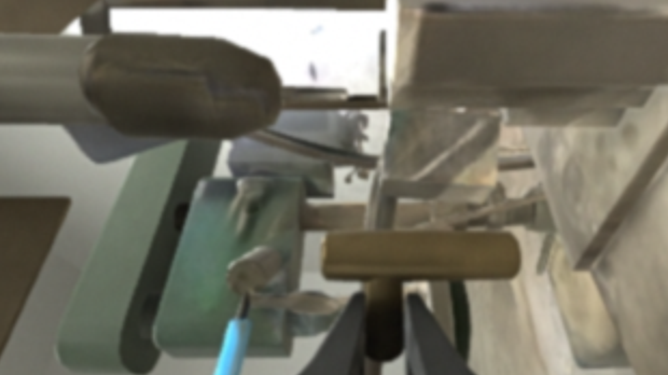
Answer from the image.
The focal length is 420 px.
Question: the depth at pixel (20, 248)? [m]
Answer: 0.221 meters

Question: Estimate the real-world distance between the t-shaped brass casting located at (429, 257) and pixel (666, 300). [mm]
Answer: 93 millimeters

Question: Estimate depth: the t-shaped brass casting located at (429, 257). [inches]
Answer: 3.8 inches

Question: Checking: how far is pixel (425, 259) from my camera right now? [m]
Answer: 0.098 meters

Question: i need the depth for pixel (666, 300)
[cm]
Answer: 12.6 centimeters

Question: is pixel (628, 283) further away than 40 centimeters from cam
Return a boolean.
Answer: false

